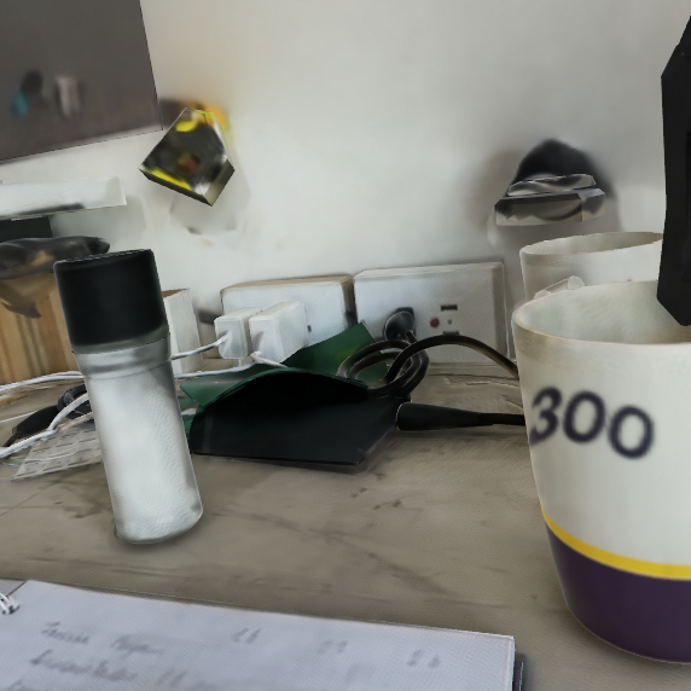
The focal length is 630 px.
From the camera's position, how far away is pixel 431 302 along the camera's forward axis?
0.51m

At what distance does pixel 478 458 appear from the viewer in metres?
0.34

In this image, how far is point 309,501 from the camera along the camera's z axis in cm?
32.1

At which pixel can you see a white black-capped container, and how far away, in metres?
(168, 488), 0.297 metres

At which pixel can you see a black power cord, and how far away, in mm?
(414,364), 433 mm

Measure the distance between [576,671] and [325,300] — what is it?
38.7 centimetres

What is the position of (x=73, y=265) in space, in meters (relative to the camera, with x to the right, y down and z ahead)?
(-0.115, -0.034, 0.268)

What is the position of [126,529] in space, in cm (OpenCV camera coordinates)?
(-10.3, 8.7, 29.9)

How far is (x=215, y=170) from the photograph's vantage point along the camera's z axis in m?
0.53

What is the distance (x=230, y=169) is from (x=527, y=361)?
1.370 ft

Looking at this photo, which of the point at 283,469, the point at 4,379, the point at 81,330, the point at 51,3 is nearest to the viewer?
the point at 81,330

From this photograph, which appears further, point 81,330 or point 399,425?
point 399,425

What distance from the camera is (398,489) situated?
32.1cm

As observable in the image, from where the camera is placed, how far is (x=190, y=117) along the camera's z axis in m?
0.54

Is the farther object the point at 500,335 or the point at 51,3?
the point at 51,3

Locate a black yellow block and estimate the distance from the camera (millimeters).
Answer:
(183, 157), 529 millimeters

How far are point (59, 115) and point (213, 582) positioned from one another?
0.55 metres

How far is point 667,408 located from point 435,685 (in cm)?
10.2

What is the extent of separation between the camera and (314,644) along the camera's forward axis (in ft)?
0.67

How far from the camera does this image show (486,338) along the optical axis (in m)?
0.50

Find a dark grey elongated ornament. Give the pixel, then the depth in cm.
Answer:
(18,262), 52.7 cm
